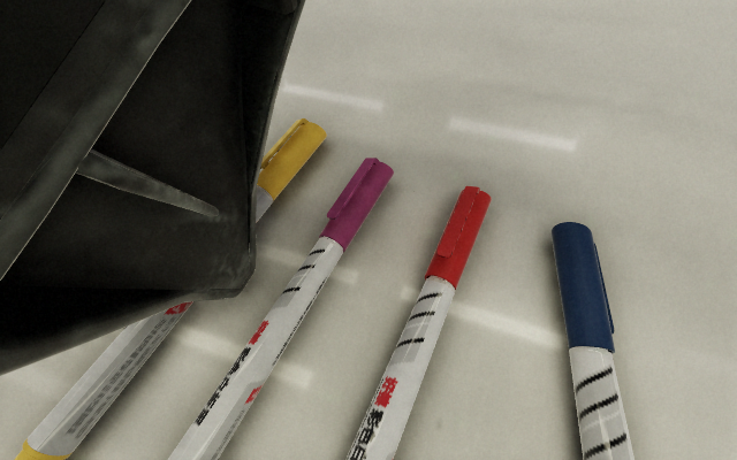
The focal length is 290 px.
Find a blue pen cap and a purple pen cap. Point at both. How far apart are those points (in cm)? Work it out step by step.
Blue pen cap: at (579, 258), depth ~ 9.2 cm
Purple pen cap: at (357, 200), depth ~ 10.6 cm
Offset across the image ~ 7.5 cm
Depth offset = 10.6 - 9.2 = 1.4 cm
Total distance = sqrt(offset across the image**2 + depth offset**2) = sqrt(7.5**2 + 1.4**2) = 7.6 cm
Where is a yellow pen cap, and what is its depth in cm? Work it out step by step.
Pixel: (294, 159)
Edge pixels: (274, 145), (301, 167)
Size in pixels = sqrt((301 - 274)**2 + (167 - 145)**2) = 35 px
Physical size ~ 1.4 cm
Distance from the camera = focal length * physical size / size in pixels = 290 * 1.4 / 35 = 11.6 cm
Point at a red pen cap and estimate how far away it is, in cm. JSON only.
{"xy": [453, 248], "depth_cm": 9.2}
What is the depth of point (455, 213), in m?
0.100
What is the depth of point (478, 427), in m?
0.081
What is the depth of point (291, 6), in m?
0.049
